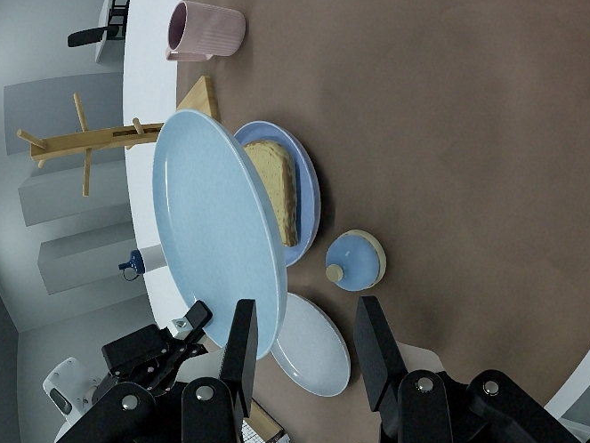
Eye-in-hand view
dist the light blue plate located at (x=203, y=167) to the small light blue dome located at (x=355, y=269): 167 mm.
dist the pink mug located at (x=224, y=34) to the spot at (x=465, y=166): 355 mm.
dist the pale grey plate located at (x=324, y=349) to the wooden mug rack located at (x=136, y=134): 464 mm.
